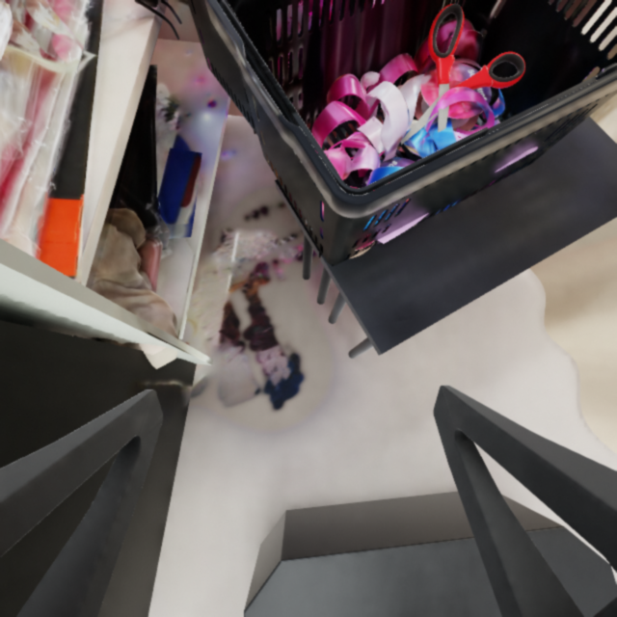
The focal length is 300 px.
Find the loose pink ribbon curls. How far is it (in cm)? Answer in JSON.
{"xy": [341, 110], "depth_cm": 42.6}
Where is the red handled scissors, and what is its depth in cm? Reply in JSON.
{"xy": [441, 61], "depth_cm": 42.5}
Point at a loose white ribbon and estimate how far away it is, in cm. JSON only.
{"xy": [392, 107], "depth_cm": 40.8}
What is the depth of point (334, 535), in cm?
54.6
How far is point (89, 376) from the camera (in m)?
0.40
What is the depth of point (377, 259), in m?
0.45
